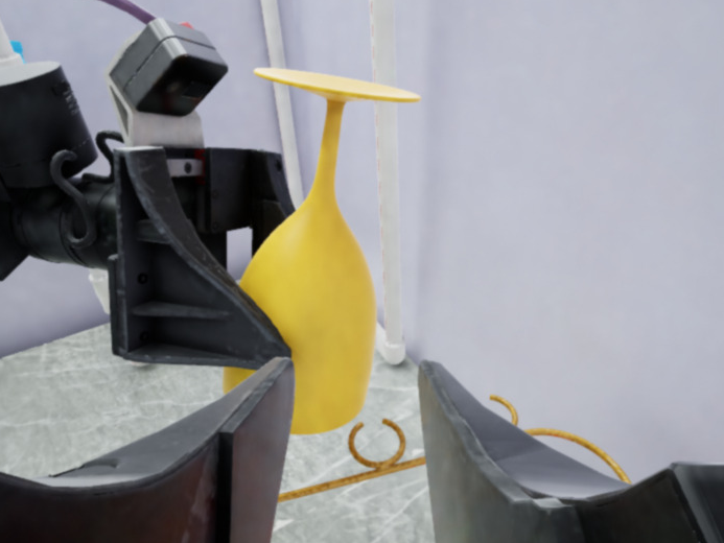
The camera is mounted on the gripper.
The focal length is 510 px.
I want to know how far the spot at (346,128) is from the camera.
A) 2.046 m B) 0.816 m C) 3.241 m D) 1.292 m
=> B
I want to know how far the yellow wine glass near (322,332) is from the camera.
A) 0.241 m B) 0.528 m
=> A
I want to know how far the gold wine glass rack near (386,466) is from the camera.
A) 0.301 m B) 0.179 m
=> A
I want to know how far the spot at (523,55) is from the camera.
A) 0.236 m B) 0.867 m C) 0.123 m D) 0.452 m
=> D
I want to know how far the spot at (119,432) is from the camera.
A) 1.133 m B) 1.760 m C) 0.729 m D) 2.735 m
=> C
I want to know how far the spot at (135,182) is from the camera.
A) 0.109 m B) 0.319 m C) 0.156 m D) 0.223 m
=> D
